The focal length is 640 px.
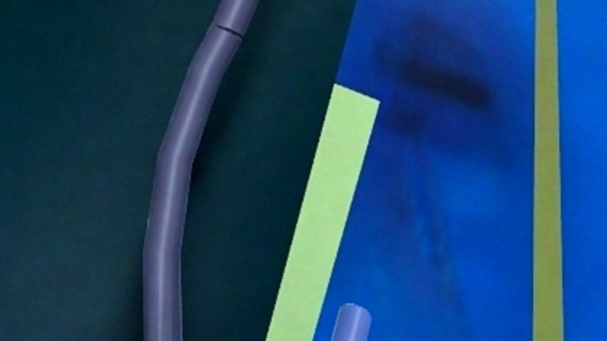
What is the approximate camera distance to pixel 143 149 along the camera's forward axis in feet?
0.747

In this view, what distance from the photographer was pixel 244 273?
0.716 feet

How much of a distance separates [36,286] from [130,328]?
0.032m

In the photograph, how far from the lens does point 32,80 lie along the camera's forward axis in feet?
0.738

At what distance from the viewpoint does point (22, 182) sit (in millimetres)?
204

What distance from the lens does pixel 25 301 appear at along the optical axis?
0.186 meters

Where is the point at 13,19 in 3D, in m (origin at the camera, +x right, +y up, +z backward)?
(-0.116, 0.061, -0.236)

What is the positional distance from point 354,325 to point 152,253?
94 mm

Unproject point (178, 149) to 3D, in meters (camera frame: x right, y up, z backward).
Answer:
(-0.034, 0.006, -0.168)

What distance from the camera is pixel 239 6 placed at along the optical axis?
0.170m

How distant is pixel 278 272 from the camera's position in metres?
0.223

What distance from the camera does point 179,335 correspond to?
6.42 inches

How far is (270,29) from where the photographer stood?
281mm

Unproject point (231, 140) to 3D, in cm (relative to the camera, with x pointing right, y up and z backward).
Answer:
(-2.8, 1.1, -24.4)
